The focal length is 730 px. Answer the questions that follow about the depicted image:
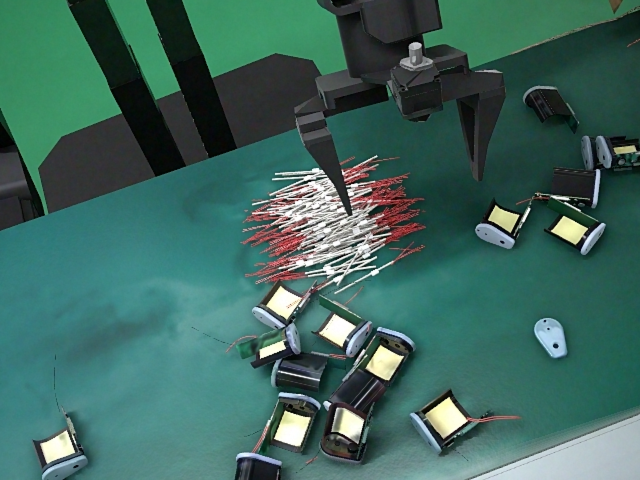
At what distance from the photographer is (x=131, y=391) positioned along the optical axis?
0.63 metres

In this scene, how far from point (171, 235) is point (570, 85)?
43.4 cm

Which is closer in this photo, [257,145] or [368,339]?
[368,339]

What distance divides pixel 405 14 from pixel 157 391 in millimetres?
370

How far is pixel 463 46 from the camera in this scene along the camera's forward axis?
184.3cm

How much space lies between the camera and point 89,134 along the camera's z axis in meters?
1.50

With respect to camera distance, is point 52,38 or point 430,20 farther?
point 52,38

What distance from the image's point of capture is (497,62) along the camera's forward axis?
78.0 cm

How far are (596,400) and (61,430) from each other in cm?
43.9

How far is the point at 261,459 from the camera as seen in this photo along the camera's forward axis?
0.56m

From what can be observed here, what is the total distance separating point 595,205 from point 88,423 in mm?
484

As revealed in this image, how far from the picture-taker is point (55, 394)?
2.052ft

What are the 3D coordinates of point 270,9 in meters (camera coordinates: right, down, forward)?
(-0.138, -0.644, 2.027)

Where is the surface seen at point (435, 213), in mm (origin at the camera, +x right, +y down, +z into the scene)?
(109, -25, 684)

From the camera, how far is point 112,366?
0.64 metres

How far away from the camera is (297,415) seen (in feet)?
1.94

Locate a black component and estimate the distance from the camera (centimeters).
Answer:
[570,181], 66.1 centimeters

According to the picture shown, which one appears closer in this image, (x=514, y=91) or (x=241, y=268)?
(x=241, y=268)
